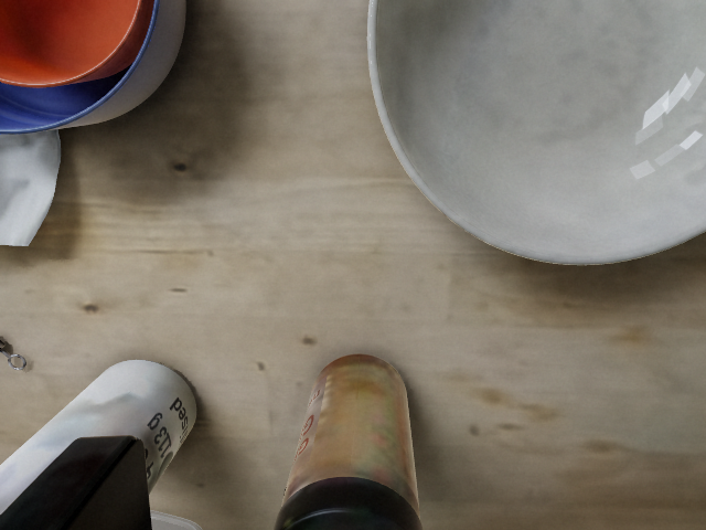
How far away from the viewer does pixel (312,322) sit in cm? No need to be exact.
23 centimetres, roughly.
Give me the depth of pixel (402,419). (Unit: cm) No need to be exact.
About 19 centimetres from the camera.
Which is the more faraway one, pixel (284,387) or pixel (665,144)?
Probably pixel (284,387).
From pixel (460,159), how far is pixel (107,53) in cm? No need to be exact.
Around 15 centimetres, point to point.
